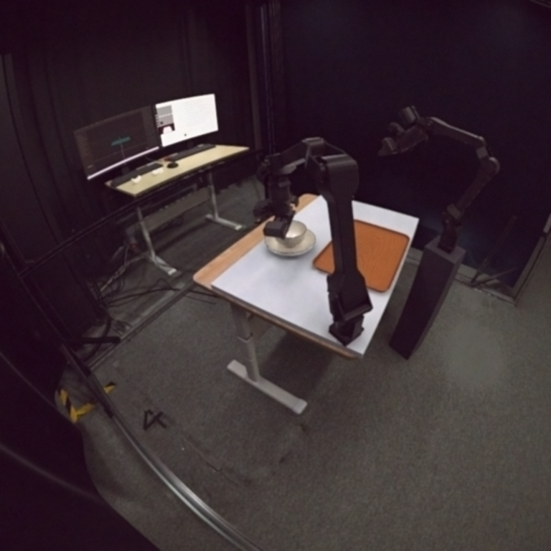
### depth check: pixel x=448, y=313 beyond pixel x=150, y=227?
no

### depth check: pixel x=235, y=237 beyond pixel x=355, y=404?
yes

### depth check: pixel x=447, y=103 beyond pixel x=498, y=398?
yes

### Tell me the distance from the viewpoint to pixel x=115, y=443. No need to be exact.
0.9 m

